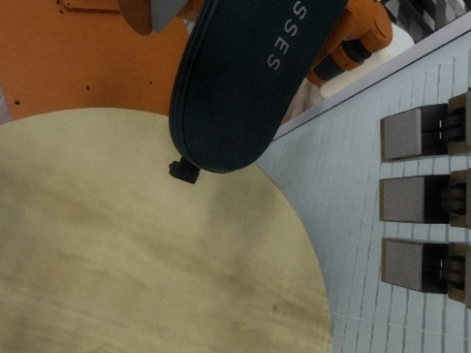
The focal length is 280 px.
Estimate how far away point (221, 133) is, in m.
0.148
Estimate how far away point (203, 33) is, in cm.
13.8
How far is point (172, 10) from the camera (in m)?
0.109
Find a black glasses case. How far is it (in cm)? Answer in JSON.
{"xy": [250, 42], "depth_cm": 13.3}
